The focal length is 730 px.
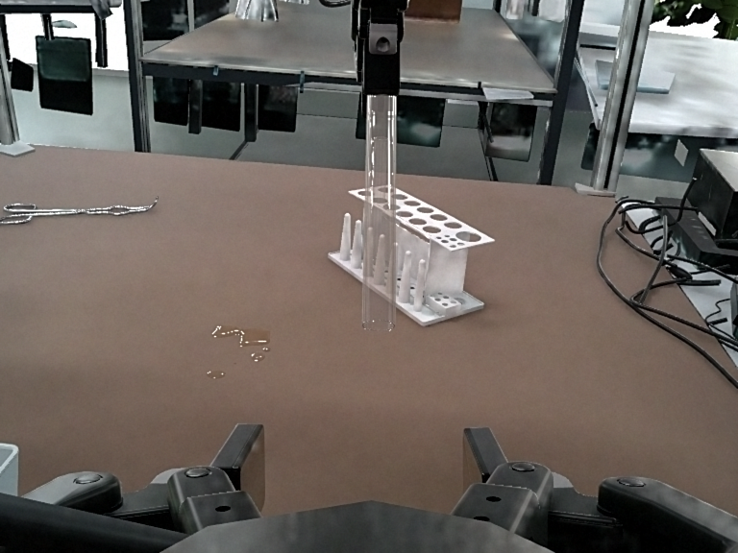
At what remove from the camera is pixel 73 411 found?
69.6 cm

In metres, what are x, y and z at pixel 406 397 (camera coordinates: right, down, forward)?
(0.039, 0.125, 0.750)

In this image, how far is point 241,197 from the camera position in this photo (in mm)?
1241

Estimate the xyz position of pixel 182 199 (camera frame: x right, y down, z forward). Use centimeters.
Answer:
(-31.1, -12.9, 121.5)

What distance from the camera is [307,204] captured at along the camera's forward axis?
4.030 feet

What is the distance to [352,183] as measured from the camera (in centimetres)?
134.0

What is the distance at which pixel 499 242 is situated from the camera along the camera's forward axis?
1135 mm

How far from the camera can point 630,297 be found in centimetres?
97.1

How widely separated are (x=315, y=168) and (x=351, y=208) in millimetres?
218

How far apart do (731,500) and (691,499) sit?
0.59m

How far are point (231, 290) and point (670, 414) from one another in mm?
535

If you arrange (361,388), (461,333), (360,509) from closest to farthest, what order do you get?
1. (360,509)
2. (361,388)
3. (461,333)

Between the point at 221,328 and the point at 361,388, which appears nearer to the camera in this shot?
the point at 361,388

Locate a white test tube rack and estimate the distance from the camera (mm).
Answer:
[447,275], 931 mm

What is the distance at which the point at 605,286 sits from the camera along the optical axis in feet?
3.33

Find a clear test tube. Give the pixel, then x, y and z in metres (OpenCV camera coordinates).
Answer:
[379,124], at (0.006, -0.089, 0.428)

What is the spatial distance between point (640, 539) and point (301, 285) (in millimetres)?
838

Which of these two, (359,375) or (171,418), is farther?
(359,375)

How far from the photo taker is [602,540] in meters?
0.14
